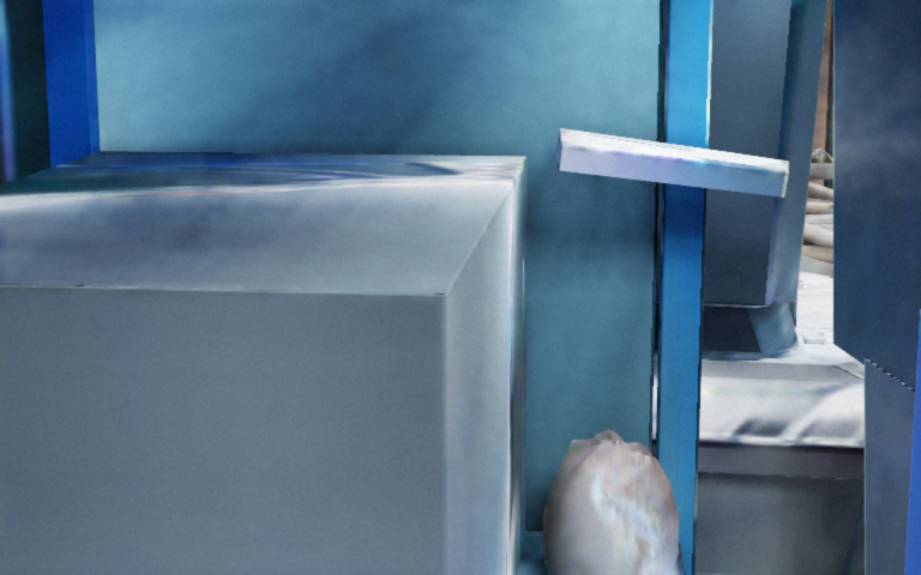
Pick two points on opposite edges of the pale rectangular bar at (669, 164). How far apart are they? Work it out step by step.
Physical size: about 13.0 cm
Opposite edges: (556, 148), (787, 181)
Size in the image = sqrt((787 - 556)^2 + (181 - 148)^2) = 233 px
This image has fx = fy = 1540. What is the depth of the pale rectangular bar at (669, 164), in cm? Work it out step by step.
Distance = focal length * physical size / size in the image = 1540 * 13.0 / 233 = 85.9 cm
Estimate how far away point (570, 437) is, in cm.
95.3
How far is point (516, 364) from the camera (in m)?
0.848
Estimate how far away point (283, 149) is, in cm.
93.0
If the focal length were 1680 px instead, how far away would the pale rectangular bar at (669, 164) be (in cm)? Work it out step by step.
Distance = focal length * physical size / size in the image = 1680 * 13.0 / 233 = 93.7 cm
